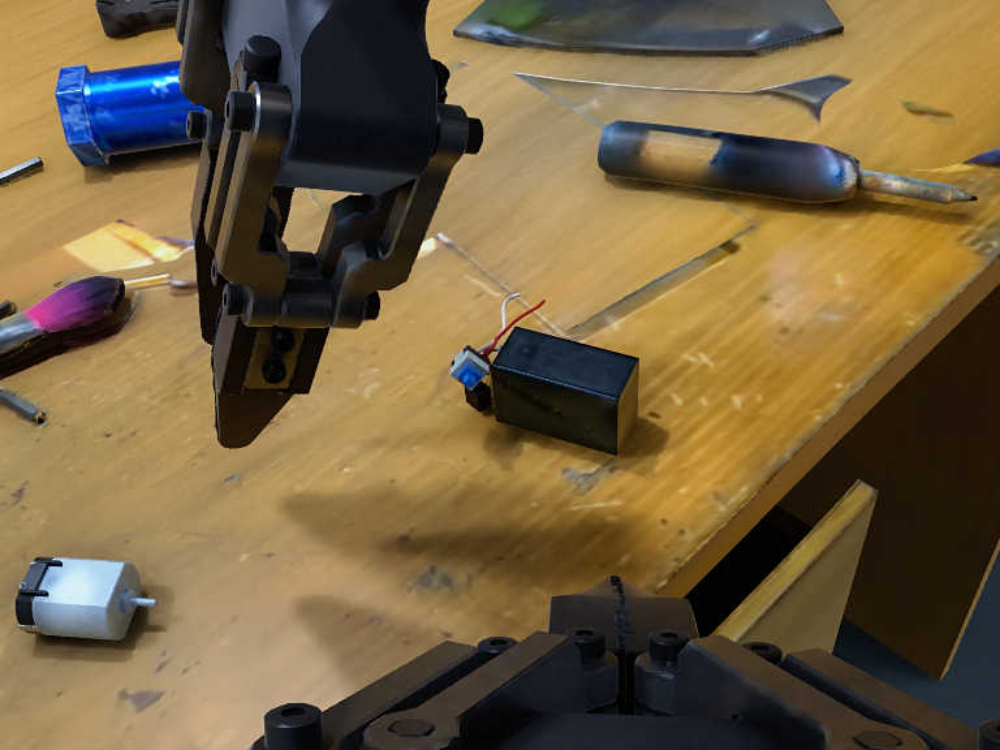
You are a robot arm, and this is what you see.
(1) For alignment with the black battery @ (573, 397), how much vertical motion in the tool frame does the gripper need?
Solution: 2.8 centimeters up
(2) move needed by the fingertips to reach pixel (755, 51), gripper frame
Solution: 6.4 centimeters to the right / 14.8 centimeters up / 26.2 centimeters forward
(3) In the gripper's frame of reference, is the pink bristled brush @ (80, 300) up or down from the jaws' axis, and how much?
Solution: 5.1 centimeters up
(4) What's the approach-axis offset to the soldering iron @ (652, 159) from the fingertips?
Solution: About 18.4 centimeters
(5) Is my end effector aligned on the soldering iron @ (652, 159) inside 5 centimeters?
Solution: No
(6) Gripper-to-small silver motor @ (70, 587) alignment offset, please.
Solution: 13.7 centimeters to the left / 1.6 centimeters down
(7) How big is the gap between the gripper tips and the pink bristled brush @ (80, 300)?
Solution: About 22.2 centimeters
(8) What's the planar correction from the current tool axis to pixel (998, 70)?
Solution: 16.0 centimeters to the right / 13.8 centimeters up
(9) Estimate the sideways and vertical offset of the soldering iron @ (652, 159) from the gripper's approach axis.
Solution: 1.8 centimeters to the right / 9.9 centimeters up
